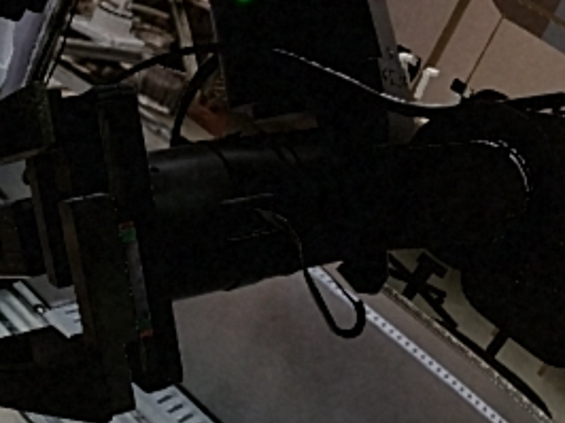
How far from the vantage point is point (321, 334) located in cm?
66.9

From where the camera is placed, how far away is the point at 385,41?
0.789ft

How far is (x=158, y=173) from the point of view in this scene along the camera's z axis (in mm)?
209

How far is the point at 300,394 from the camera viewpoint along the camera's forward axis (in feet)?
1.80

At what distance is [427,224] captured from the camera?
20.2 cm

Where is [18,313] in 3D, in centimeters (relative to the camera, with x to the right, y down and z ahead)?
(-20.4, 7.6, 45.4)

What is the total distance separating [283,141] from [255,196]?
35 millimetres

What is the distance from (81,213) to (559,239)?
15.3 cm

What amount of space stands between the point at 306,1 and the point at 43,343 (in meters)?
0.16

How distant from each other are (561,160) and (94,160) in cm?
16.3

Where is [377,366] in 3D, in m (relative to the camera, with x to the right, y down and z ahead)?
(0.105, 0.164, 0.669)

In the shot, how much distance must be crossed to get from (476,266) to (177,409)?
1.028 ft

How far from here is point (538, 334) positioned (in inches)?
64.29

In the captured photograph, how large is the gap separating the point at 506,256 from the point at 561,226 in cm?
2.2

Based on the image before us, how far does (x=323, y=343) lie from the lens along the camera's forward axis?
0.65m

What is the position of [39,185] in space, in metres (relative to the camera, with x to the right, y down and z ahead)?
(-0.088, -0.011, 0.220)

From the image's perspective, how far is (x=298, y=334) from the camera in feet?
2.11

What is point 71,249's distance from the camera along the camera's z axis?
0.629ft
